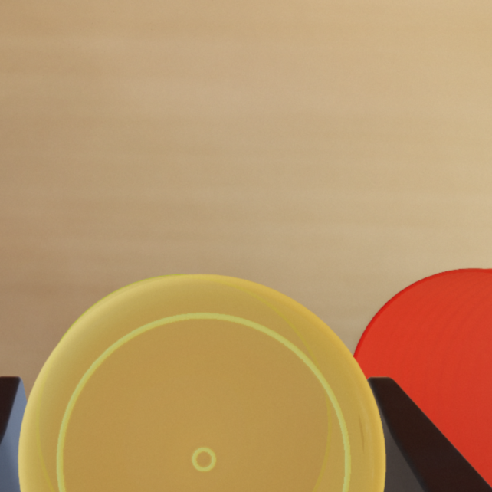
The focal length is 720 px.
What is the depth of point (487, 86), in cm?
21.9
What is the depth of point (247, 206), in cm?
21.6
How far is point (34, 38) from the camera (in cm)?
22.2
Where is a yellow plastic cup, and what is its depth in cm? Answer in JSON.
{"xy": [312, 435], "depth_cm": 10.3}
